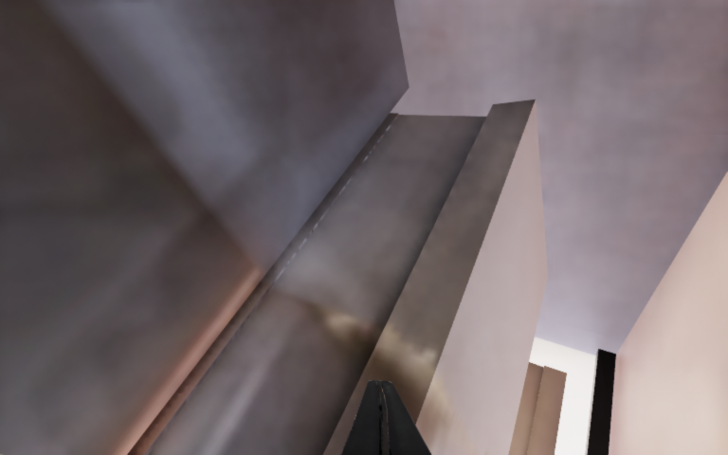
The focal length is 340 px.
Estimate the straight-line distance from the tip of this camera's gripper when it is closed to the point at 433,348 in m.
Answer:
0.054

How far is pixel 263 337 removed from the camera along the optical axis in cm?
18.5

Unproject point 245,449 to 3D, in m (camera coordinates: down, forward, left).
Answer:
(0.097, 0.148, 0.052)

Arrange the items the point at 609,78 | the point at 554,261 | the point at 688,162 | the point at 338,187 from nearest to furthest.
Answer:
the point at 338,187
the point at 609,78
the point at 688,162
the point at 554,261

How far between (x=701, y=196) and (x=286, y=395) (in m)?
0.679

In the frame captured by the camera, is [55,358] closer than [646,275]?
Yes

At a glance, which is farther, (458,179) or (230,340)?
(458,179)

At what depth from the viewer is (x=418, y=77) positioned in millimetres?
600

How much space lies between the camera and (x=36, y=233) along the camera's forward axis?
0.367ft

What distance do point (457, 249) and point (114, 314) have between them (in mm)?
155

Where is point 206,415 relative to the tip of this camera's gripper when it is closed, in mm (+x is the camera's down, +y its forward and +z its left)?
(40, 66, 79)

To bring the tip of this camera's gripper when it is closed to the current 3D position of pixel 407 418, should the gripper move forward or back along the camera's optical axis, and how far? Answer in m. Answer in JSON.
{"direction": "back", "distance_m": 0.020}

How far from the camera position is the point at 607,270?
28.45 inches

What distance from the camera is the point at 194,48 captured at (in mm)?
145

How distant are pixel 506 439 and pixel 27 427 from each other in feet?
0.960

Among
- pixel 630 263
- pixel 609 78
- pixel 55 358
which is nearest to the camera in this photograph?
pixel 55 358

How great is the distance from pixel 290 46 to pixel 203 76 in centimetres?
6.0

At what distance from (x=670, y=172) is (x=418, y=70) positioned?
423 millimetres

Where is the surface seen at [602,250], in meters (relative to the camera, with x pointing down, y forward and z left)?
(0.047, 0.690, -0.481)

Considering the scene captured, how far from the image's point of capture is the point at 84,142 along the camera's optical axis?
4.66 inches

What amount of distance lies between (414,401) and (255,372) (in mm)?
84

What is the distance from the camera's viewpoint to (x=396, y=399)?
0.086 meters

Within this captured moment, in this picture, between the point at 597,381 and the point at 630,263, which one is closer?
the point at 630,263

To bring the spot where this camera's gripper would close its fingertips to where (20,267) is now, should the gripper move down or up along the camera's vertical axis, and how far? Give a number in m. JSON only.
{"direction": "up", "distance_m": 0.037}

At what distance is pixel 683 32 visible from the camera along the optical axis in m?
0.403

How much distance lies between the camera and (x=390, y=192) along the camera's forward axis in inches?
9.41

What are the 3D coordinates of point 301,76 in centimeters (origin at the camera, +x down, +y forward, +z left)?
(-8.9, 20.0, 3.6)
